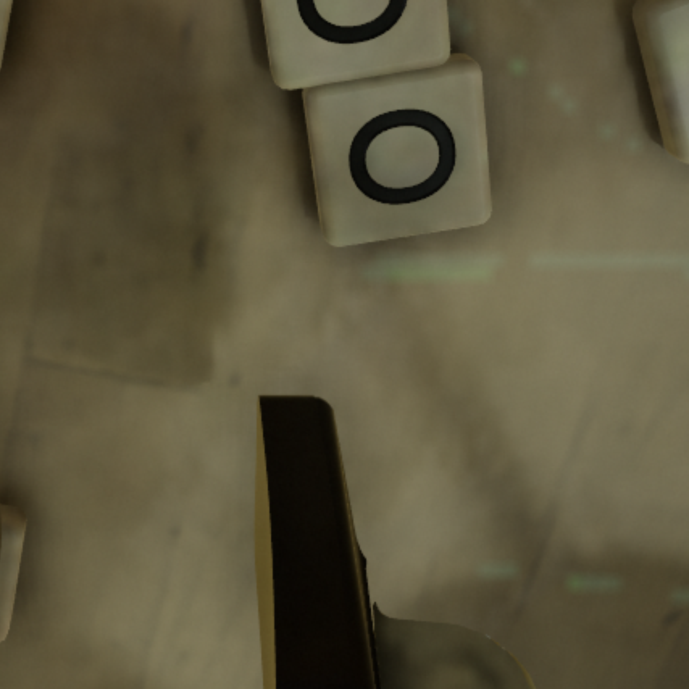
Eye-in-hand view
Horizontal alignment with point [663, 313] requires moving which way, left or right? Right.
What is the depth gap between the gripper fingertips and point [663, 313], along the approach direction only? 23 millimeters.
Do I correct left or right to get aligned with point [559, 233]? Right.
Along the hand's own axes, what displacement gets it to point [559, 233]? Right by 50 millimeters, up by 15 millimeters, forward by 24 millimeters.
